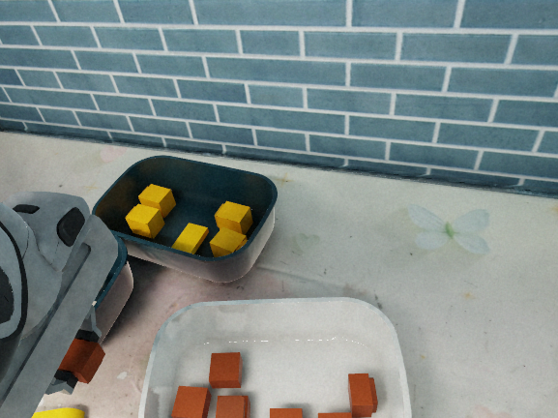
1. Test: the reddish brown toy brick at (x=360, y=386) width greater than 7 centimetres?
No.
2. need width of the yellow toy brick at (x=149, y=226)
Roughly 5.5 centimetres.
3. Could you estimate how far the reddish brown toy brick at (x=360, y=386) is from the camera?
Roughly 43.4 centimetres.
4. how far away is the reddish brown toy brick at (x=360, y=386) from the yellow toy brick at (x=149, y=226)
Roughly 35.9 centimetres.
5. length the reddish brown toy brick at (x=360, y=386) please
Roughly 4.3 centimetres.
